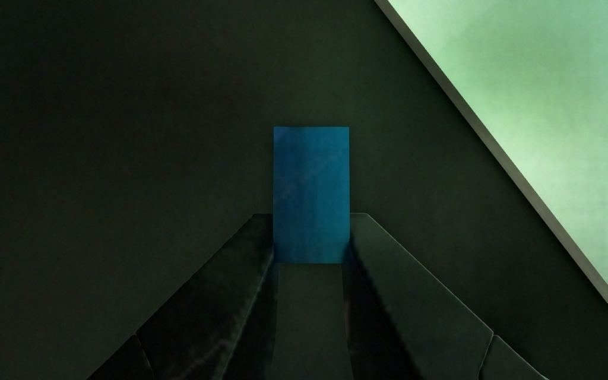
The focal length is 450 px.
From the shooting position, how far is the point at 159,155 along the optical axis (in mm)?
111

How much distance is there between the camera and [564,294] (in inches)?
4.25

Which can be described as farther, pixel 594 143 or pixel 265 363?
pixel 594 143

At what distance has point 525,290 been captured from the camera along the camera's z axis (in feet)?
0.355

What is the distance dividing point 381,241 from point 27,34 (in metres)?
0.106

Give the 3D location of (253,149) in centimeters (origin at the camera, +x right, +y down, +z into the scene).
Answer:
(-1.3, -1.0, 11.1)

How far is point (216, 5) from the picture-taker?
11.4 centimetres

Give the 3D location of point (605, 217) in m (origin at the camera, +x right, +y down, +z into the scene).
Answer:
(0.069, 0.006, 0.103)

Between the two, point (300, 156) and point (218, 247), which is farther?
point (218, 247)

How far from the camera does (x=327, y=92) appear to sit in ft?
0.369

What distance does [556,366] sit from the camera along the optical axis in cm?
10.7

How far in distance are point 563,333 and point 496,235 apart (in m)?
0.028

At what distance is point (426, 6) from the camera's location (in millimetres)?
107

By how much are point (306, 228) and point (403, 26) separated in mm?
66

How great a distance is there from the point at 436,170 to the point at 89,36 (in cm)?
9.4

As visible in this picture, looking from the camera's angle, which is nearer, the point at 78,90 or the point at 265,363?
the point at 265,363

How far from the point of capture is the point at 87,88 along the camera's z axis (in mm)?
112
